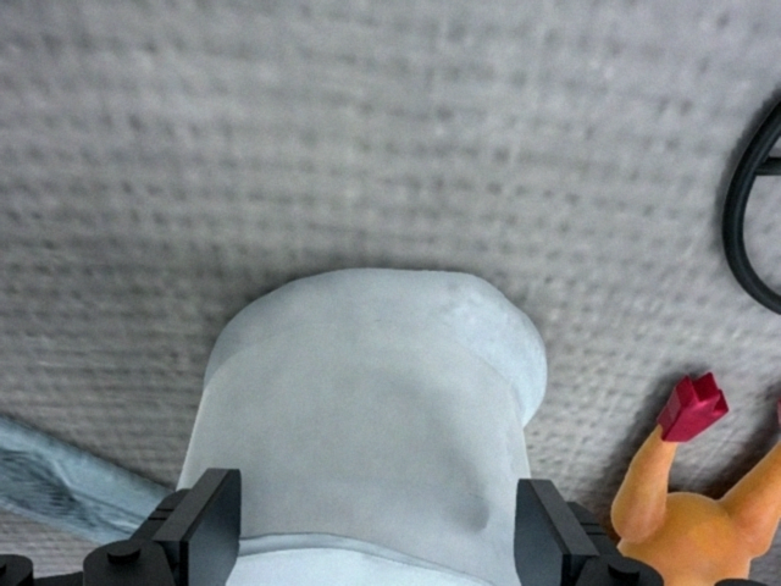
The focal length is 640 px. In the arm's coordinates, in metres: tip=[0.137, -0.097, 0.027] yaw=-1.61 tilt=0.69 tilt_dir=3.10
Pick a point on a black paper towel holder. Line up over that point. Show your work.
Black paper towel holder: pixel (759, 159)
Going straight down, the gripper lands at: (389, 256)
Error right in the picture ≈ 0.100 m
Error up in the picture ≈ 0.046 m
Picture right, in the arm's axes = (cos(yaw), sin(yaw)) = (cos(-1.61), sin(-1.61)) = (-0.039, -0.999)
Picture up, in the arm's axes = (-sin(yaw), cos(yaw)) = (0.999, -0.039)
Move = error right * picture right + error up * picture up = 0.100 * (-0.039, -0.999) + 0.046 * (0.999, -0.039) = (0.042, -0.102) m
Goal = tip + move = (0.137, -0.097) + (0.042, -0.102) = (0.179, -0.199) m
Distance to move = sqrt(0.042^2 + (-0.102)^2) = 0.110 m
Lined up to begin with (within 0.02 m)? 0.110 >= 0.02, so no
